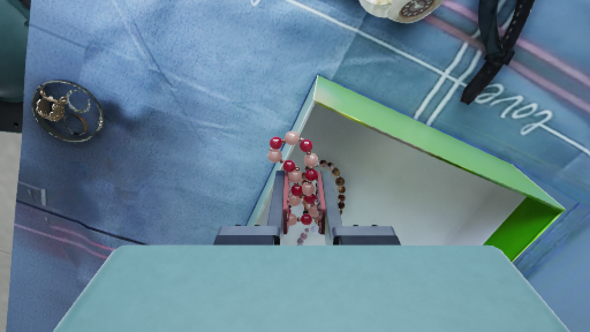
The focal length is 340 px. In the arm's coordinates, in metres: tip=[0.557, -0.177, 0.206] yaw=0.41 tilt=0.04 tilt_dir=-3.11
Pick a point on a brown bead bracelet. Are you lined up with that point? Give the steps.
Brown bead bracelet: pixel (341, 183)
Going straight down, the gripper lands at: (305, 124)
Gap right in the picture ≈ 0.036 m
Gap up in the picture ≈ -0.056 m
Picture right, in the arm's axes = (cos(yaw), sin(yaw)) = (cos(0.41), sin(0.41)) = (0.917, 0.399)
Picture up, in the arm's axes = (-sin(yaw), cos(yaw)) = (-0.399, 0.917)
Move = gap right · picture right + gap up · picture up = 0.036 · (0.917, 0.399) + (-0.056) · (-0.399, 0.917) = (0.055, -0.037) m
Target = tip + move = (0.557, -0.177) + (0.055, -0.037) = (0.612, -0.214) m
Distance to move = √(0.055² + (-0.037)²) = 0.066 m
Lined up (within 0.02 m)? 0.066 ≥ 0.02, so no
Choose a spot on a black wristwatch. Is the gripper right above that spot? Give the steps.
Black wristwatch: pixel (492, 65)
Going straight down, the gripper lands at: (305, 124)
Gap right in the picture ≈ 0.150 m
Gap up in the picture ≈ 0.054 m
Picture right, in the arm's axes = (cos(yaw), sin(yaw)) = (cos(0.41), sin(0.41)) = (0.917, 0.399)
Picture up, in the arm's axes = (-sin(yaw), cos(yaw)) = (-0.399, 0.917)
Move = gap right · picture right + gap up · picture up = 0.150 · (0.917, 0.399) + 0.054 · (-0.399, 0.917) = (0.116, 0.109) m
Target = tip + move = (0.557, -0.177) + (0.116, 0.109) = (0.673, -0.068) m
Distance to move = √(0.116² + 0.109²) = 0.159 m
Lined up (within 0.02 m)? 0.159 ≥ 0.02, so no
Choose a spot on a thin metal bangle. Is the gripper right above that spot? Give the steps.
Thin metal bangle: pixel (33, 107)
Going straight down, the gripper lands at: (305, 124)
Gap right in the picture ≈ -0.244 m
Gap up in the picture ≈ 0.014 m
Picture right, in the arm's axes = (cos(yaw), sin(yaw)) = (cos(0.41), sin(0.41)) = (0.917, 0.399)
Picture up, in the arm's axes = (-sin(yaw), cos(yaw)) = (-0.399, 0.917)
Move = gap right · picture right + gap up · picture up = -0.244 · (0.917, 0.399) + 0.014 · (-0.399, 0.917) = (-0.229, -0.085) m
Target = tip + move = (0.557, -0.177) + (-0.229, -0.085) = (0.328, -0.262) m
Distance to move = √((-0.229)² + (-0.085)²) = 0.244 m
Lined up (within 0.02 m)? 0.244 ≥ 0.02, so no
